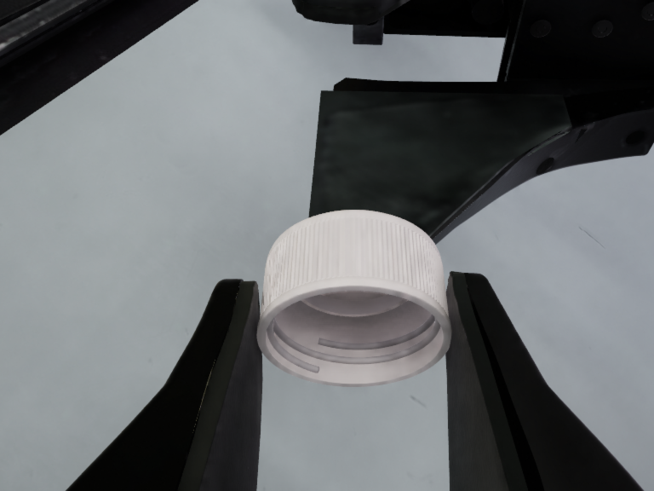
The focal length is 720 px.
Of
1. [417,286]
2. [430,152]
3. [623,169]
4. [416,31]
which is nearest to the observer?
[417,286]

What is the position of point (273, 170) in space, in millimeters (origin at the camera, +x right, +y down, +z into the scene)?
(-30, -42, 409)

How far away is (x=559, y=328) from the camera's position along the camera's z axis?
0.464 meters

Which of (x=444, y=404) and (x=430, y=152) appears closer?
(x=430, y=152)

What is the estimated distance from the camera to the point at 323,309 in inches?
4.95

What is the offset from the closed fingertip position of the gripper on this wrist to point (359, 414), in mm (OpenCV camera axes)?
(12, 66, 232)

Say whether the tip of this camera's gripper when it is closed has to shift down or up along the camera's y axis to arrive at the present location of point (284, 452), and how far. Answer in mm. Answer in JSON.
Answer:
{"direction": "down", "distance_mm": 75}

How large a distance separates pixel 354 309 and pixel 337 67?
0.386 metres

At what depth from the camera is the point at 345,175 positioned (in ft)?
0.631

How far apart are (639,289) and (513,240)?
0.124m

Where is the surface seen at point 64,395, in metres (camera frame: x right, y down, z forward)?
(-0.103, 0.059, 0.288)

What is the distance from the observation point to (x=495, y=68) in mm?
600

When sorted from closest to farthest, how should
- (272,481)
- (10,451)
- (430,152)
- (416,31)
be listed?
(430,152) → (416,31) → (10,451) → (272,481)

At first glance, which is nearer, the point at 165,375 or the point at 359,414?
the point at 165,375

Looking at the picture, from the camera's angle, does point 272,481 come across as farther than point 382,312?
Yes

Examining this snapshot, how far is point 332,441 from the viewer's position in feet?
1.104

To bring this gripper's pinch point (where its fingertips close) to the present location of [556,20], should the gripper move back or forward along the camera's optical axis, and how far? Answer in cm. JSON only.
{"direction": "forward", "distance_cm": 7.7}

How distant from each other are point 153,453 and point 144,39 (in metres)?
0.370

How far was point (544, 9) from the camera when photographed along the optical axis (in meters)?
0.195

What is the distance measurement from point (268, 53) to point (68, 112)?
0.147 meters

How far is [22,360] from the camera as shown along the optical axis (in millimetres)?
287

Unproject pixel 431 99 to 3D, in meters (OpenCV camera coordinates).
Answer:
(0.030, -0.042, 0.208)

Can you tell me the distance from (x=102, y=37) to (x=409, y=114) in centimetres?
29.7

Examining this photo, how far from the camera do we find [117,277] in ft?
1.070

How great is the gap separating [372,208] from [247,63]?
28.7 centimetres

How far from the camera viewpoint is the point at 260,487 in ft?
1.009

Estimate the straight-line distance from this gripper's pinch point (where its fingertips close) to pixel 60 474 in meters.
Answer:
0.196
